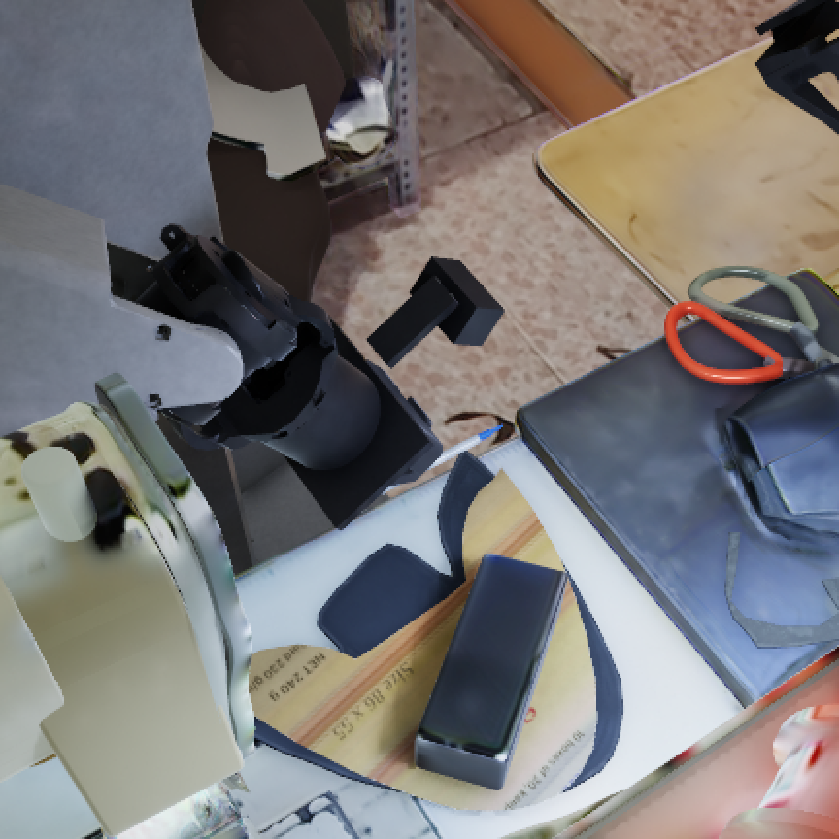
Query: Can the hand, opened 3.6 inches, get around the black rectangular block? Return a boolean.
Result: True
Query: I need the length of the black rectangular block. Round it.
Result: Roughly 5 inches.
